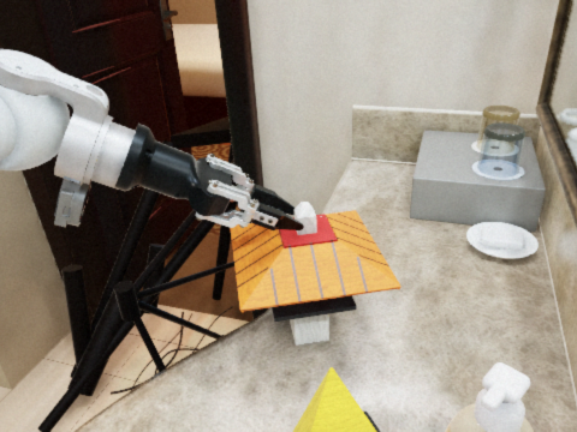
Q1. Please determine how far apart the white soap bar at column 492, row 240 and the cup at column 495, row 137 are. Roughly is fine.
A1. 18 cm

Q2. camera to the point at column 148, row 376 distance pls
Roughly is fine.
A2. 165 cm

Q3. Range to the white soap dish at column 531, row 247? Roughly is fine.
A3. 79 cm

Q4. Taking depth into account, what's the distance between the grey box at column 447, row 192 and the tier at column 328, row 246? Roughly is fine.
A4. 40 cm

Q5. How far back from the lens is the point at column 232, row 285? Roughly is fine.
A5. 207 cm

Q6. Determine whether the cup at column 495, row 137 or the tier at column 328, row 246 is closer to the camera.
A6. the tier

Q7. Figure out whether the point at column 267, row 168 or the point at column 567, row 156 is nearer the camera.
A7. the point at column 567, row 156

